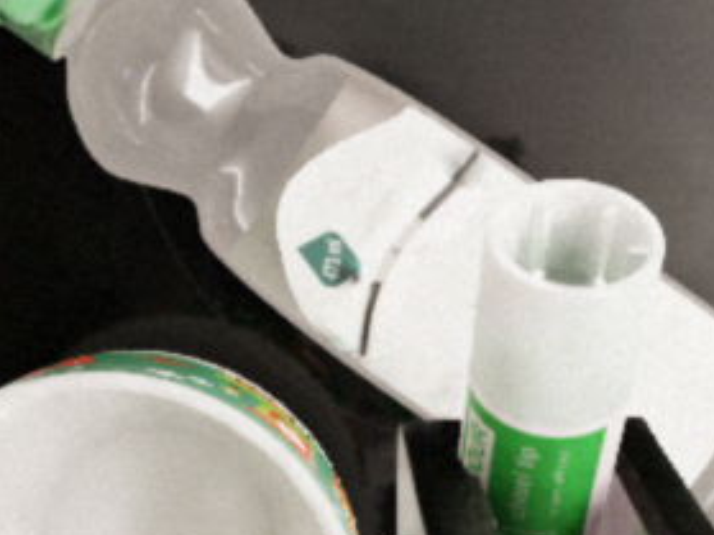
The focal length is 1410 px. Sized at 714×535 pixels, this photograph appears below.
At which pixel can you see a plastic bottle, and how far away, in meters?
(382,231), 0.346 meters

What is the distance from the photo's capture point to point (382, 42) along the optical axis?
0.397m

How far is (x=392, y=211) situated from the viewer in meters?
0.346

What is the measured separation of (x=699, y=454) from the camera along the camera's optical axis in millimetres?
349

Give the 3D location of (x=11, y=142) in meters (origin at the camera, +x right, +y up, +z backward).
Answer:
(-0.099, 0.036, -0.399)

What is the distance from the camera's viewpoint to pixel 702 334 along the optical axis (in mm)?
348

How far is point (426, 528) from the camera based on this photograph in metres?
0.143

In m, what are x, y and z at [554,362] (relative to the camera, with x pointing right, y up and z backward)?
(0.019, -0.009, -0.137)

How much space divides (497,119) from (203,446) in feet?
0.404

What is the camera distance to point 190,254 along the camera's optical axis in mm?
401

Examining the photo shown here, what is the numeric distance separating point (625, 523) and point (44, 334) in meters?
0.279

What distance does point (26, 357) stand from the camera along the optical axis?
403mm

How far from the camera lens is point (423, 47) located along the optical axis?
1.303 ft
